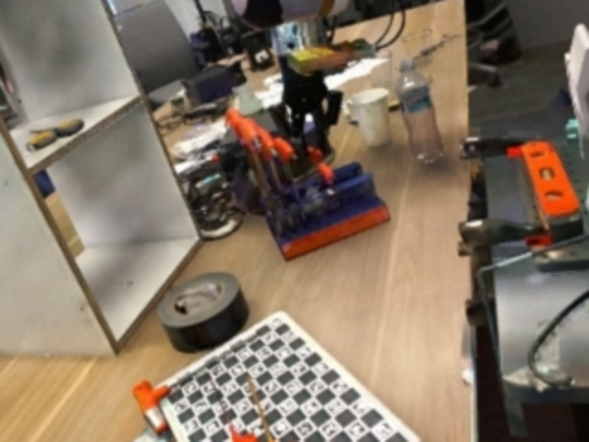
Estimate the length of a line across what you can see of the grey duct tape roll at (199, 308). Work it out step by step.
Physical span ≈ 12.1 cm
Opposite edges: (165, 331), (242, 293)
Apparent span = √((242 - 165)² + (331 - 293)²) = 86 px
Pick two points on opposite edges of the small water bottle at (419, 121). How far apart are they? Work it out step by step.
Physical span ≈ 18.8 cm
Opposite edges: (407, 68), (429, 161)
Apparent span = √((429 - 407)² + (161 - 68)²) = 96 px
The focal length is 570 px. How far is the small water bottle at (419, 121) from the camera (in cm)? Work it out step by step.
Distance = focal length · physical span / apparent span = 570 · 18.8 / 96 = 111.6 cm
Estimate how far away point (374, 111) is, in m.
1.240
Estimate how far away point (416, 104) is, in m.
1.068
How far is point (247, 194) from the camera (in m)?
1.129
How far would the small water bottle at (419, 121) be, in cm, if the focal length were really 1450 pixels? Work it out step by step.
Distance = focal length · physical span / apparent span = 1450 · 18.8 / 96 = 284.0 cm
